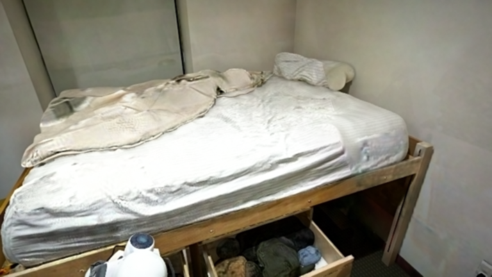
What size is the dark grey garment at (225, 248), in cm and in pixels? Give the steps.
True size ≈ 12.0 cm
Endpoints: (216, 248), (239, 248)
Size in pixels = 239 - 216 = 23 px
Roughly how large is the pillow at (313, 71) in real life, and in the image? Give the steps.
True size ≈ 67.8 cm
Endpoints: (274, 64), (352, 79)
Size in pixels = sqrt((352 - 274)^2 + (79 - 64)^2) = 79 px
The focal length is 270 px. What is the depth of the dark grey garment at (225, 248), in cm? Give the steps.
Distance = focal length * true size / size in pixels = 270 * 12.0 / 23 = 140.9 cm
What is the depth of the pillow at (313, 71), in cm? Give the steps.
Distance = focal length * true size / size in pixels = 270 * 67.8 / 79 = 231.7 cm
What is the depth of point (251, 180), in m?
1.150
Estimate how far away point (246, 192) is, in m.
1.151
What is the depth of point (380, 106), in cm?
189.4
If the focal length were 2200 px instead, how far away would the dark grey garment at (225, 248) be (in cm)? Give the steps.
Distance = focal length * true size / size in pixels = 2200 * 12.0 / 23 = 1147.8 cm
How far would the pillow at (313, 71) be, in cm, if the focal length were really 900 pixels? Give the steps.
Distance = focal length * true size / size in pixels = 900 * 67.8 / 79 = 772.4 cm
